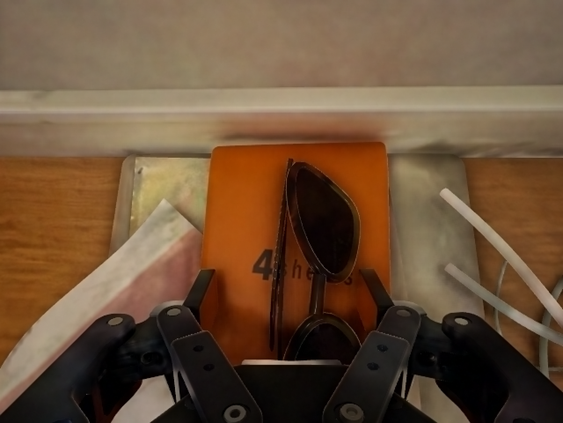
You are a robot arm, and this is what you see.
the spot at pixel (475, 119) horizontal side vs hand	Right.
finger-to-spot at pixel (411, 214) gap	8.6 centimeters.
the spot at pixel (252, 119) lateral displacement from the fingertips	Left 1.8 centimeters.
